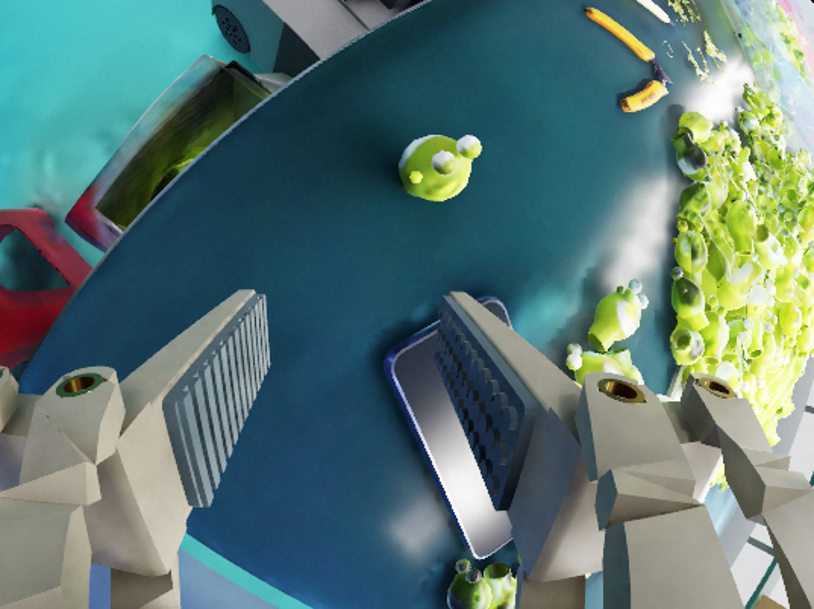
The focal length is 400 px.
Q1. How much approach distance remains between the fingertips and the yellow handled wire cutters at (644, 102) (centimeters)? Tell me briefly.
A1. About 20.9 centimeters along the axis.

Q2. Give the along-axis distance from the fingertip plane to the spot at pixel (502, 564). Report lengths in centimeters. Tell me briefly.
A2. 8.3 centimeters from the fingertips.

Q3. Please report the left/right offset of the yellow handled wire cutters at (644, 102) from the gripper. Report lengths in centimeters. Tell me briefly.
A3. Roughly 25.1 centimeters right.

Q4. Vertically, in the tool's frame, how far is it from the tool tip's line to the yellow handled wire cutters at (644, 102) (centimeters)? Tell me briefly.
A4. Moving 14.4 centimeters up aligns it.

